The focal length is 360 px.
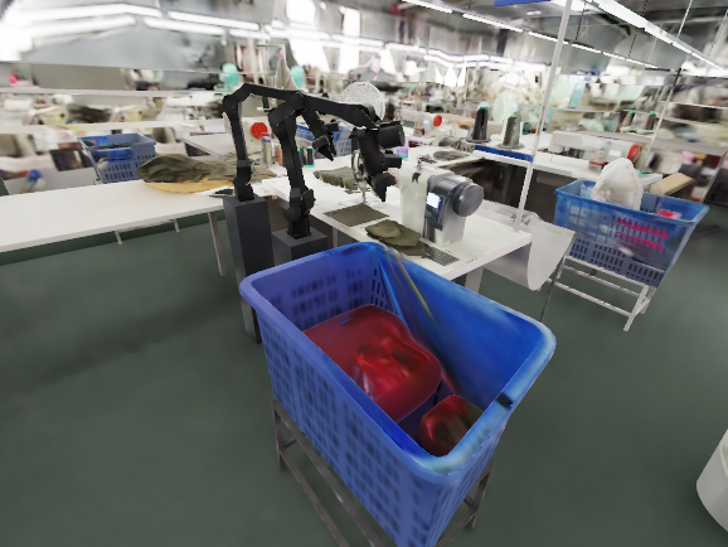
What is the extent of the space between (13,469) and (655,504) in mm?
2153

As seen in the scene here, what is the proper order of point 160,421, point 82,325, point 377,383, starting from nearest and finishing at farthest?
point 377,383
point 160,421
point 82,325

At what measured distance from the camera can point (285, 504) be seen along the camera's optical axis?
1.15 meters

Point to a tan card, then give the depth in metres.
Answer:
(207, 185), 1.816 metres

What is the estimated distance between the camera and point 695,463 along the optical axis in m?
1.31

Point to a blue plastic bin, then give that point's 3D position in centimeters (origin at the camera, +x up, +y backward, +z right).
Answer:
[373, 456], at (-34.7, -67.9, 1.9)

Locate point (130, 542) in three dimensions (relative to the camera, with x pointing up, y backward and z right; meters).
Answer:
(-0.771, -1.055, -0.669)

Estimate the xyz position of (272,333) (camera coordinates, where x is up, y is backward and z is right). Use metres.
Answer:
(-0.149, -0.900, -0.226)

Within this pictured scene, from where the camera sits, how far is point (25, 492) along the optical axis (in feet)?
3.84

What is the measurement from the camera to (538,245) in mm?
1620

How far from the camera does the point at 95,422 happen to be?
4.587 feet

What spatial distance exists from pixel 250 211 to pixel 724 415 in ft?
7.33

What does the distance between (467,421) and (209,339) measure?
1.42m

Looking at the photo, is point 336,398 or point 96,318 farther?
point 96,318

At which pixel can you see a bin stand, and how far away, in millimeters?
(355, 516), 822 millimeters

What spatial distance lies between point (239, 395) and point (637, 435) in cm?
164.3

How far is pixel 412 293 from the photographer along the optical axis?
1.06 m

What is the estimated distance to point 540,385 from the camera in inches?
64.40

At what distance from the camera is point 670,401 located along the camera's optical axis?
61.90 inches

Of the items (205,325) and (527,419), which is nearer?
(527,419)
